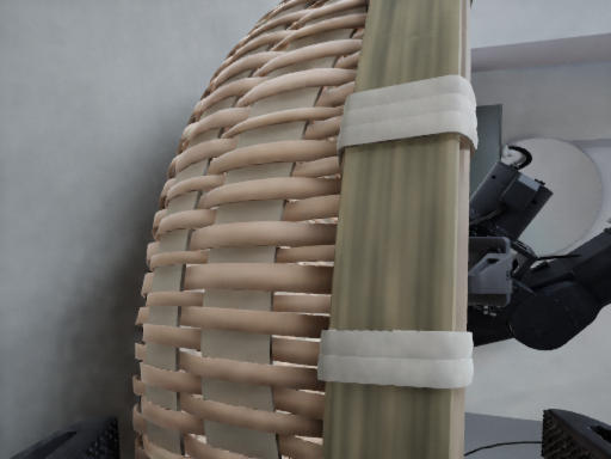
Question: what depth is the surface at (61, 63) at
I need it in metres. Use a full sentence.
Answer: The surface at (61, 63) is at a depth of 0.106 meters.

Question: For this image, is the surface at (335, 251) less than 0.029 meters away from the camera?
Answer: No

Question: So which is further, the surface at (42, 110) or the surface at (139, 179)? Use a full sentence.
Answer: When the surface at (42, 110) and the surface at (139, 179) are compared by camera distance, the farther is the surface at (139, 179).

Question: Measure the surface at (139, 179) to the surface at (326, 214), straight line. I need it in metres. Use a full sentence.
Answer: Between the surface at (139, 179) and the surface at (326, 214), the distance is 0.088 meters.

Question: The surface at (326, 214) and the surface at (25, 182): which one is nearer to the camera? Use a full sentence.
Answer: Of the surface at (326, 214) and the surface at (25, 182), the shallower in depth is the surface at (326, 214).

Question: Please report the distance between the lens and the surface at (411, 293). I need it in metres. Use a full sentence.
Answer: In camera coordinates, the surface at (411, 293) has a depth of 0.055 meters.

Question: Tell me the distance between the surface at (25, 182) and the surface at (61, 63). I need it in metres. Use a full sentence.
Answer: Going straight from the surface at (25, 182) to the surface at (61, 63) covers 0.030 meters.

